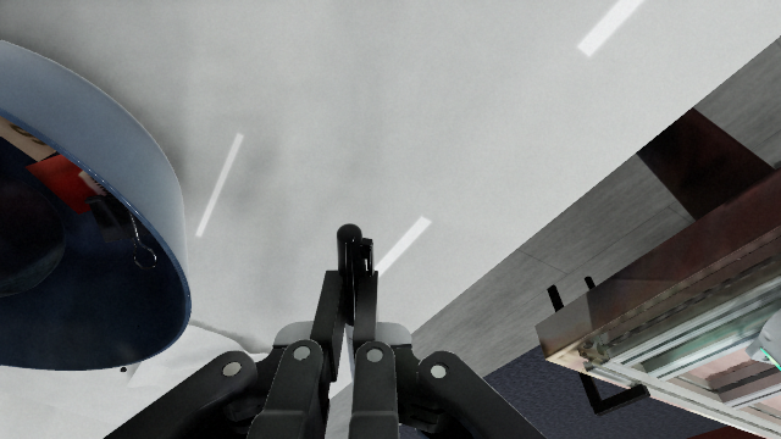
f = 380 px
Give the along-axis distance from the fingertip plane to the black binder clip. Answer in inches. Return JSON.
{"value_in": 1.8}
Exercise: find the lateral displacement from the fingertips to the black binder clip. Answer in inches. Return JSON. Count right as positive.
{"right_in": -4.7}
